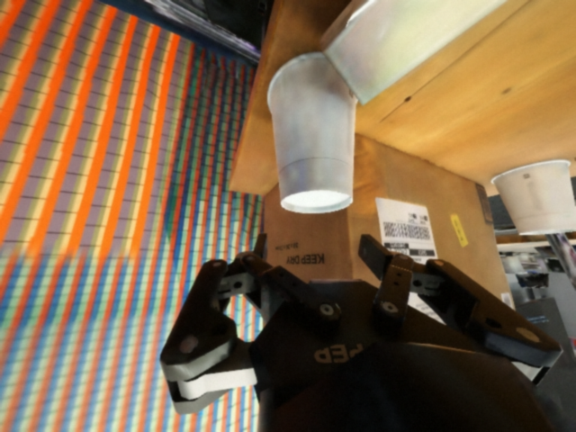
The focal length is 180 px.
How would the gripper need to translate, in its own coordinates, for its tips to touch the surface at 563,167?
16.4 inches right, 2.0 inches up and 4.6 inches forward.
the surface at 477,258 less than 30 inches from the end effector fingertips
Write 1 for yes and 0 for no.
1
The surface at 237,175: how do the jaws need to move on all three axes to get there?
4.2 inches left, 1.4 inches up and 7.7 inches forward.
